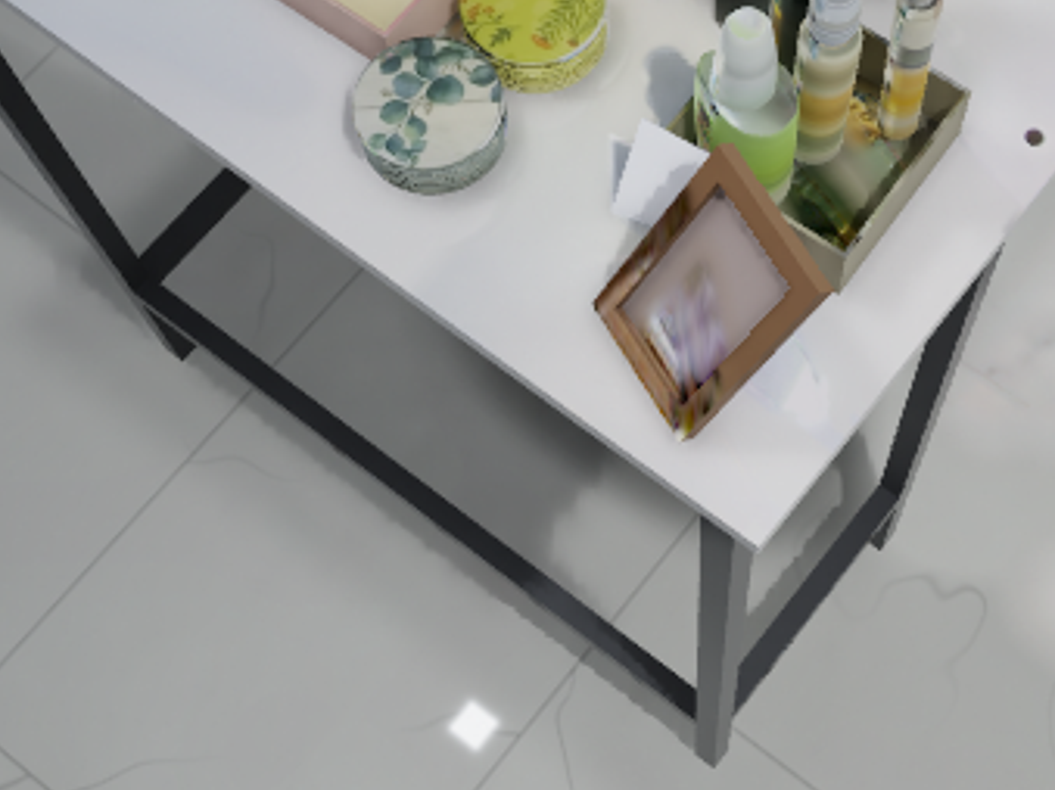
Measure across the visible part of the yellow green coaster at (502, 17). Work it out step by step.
Physical span ≈ 10.1 cm
Edge pixels: (457, 3), (606, 3)
Apparent span = 606 - 457 = 149 px
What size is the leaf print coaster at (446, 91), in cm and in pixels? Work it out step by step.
Physical span ≈ 10.2 cm
Edge pixels: (351, 104), (504, 104)
Apparent span = 504 - 351 = 153 px
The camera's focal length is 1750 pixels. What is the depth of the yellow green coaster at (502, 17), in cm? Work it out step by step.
Depth = focal length × physical span / apparent span = 1750 × 10.1 / 149 = 118.6 cm
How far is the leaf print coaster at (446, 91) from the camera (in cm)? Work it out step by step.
Depth = focal length × physical span / apparent span = 1750 × 10.2 / 153 = 116.7 cm
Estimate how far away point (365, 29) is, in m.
1.173
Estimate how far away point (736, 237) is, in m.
1.051
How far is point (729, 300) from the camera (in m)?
1.066
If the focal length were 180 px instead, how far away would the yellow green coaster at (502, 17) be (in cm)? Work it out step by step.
Depth = focal length × physical span / apparent span = 180 × 10.1 / 149 = 12.2 cm
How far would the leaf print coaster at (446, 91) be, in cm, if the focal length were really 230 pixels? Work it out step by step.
Depth = focal length × physical span / apparent span = 230 × 10.2 / 153 = 15.3 cm
